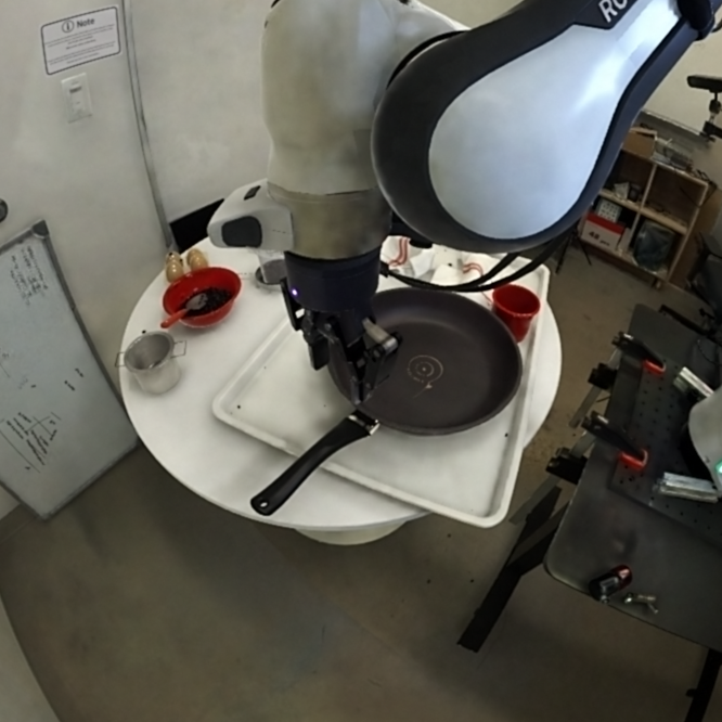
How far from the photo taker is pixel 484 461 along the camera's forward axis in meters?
0.538

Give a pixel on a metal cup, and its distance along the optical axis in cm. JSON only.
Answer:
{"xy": [157, 357], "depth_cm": 66.1}

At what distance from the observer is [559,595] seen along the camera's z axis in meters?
0.983

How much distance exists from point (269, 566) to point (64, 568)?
2.527 ft

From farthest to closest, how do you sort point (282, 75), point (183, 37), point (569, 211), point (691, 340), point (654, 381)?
point (183, 37) > point (691, 340) > point (654, 381) > point (282, 75) > point (569, 211)

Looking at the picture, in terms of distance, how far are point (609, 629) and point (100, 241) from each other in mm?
1915

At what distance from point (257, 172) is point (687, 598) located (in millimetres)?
1475

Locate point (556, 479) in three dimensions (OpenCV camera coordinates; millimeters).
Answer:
(296, 188, 539)

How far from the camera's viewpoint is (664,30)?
0.255 ft

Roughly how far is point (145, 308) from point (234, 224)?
650mm

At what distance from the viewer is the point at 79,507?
1.154 metres

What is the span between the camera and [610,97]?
0.327ft

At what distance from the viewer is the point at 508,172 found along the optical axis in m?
0.117

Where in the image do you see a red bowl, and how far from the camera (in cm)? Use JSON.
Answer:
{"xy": [224, 278], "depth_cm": 77.5}

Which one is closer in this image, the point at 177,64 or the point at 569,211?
the point at 569,211

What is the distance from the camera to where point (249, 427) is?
0.547 meters

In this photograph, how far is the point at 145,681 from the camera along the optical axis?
0.788 m

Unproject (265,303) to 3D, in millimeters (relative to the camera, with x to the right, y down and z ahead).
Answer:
(-195, -115, 781)

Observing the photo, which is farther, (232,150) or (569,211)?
(232,150)
